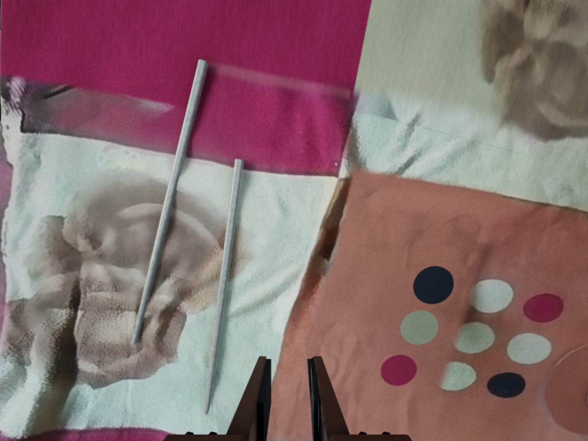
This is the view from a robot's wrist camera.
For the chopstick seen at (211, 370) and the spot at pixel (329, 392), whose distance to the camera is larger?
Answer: chopstick seen at (211, 370)
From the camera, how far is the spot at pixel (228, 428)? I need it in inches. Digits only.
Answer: 3.6
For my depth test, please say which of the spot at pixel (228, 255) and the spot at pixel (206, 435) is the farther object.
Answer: spot at pixel (228, 255)
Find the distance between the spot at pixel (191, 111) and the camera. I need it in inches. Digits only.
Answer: 7.5
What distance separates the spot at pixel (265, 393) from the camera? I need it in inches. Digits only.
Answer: 4.4
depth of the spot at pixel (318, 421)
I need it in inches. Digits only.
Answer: 4.2
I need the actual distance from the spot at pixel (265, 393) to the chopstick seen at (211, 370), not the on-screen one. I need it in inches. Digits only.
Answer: 5.8
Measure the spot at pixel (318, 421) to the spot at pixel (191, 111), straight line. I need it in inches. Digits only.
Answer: 8.3
